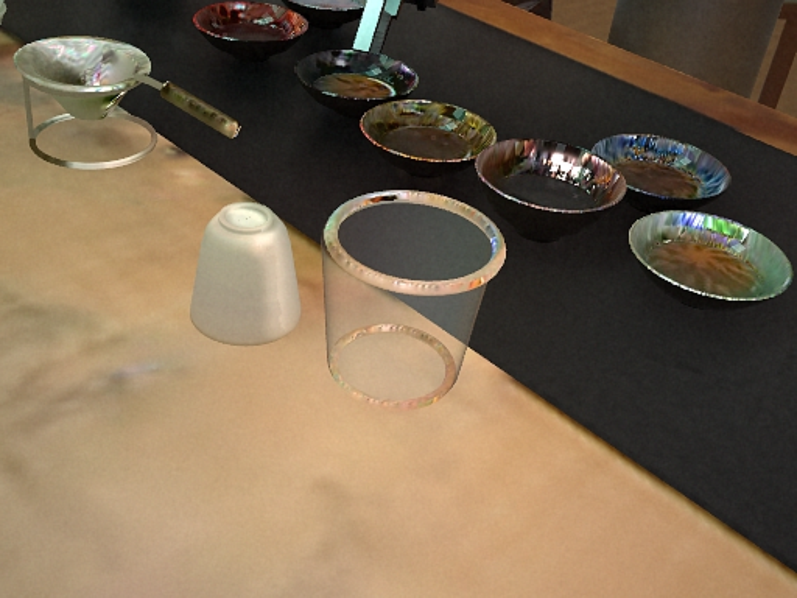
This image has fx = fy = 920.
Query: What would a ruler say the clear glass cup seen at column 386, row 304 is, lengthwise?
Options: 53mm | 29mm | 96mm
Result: 96mm
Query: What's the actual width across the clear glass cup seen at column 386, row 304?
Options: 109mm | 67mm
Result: 67mm
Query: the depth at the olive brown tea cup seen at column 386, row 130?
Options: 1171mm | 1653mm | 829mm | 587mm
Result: 587mm
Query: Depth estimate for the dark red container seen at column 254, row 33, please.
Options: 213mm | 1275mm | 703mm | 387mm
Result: 703mm
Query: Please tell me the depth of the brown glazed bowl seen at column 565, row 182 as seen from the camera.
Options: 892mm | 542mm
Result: 542mm
